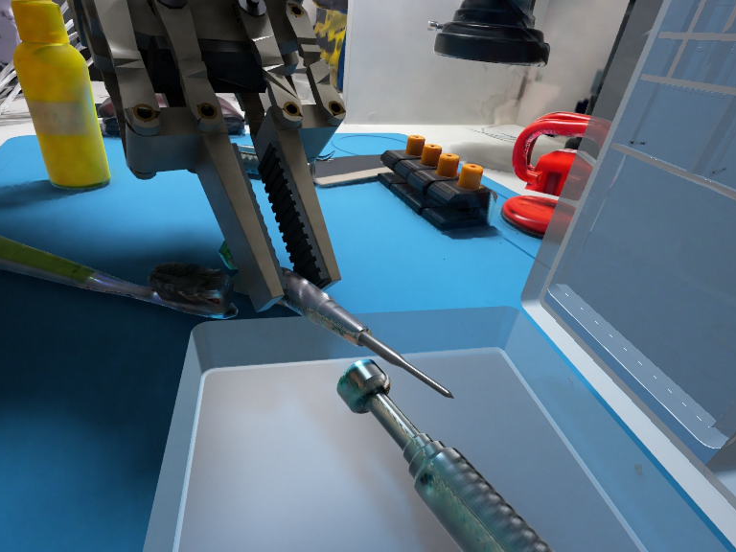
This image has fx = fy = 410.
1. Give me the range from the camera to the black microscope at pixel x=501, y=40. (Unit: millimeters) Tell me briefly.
332 mm from the camera.
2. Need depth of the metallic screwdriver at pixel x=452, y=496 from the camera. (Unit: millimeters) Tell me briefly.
Roughly 94 mm from the viewpoint.
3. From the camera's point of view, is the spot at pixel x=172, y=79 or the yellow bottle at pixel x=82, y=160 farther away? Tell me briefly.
The yellow bottle at pixel x=82, y=160, I'd say.
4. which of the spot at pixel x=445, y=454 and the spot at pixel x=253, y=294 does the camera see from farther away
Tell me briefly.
The spot at pixel x=253, y=294, I'd say.
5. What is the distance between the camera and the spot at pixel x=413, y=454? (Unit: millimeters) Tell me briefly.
106 mm.
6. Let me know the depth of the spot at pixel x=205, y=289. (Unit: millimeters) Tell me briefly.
Close to 141 mm.
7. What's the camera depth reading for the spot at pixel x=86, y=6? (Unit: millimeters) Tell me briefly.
Somewhere near 126 mm.
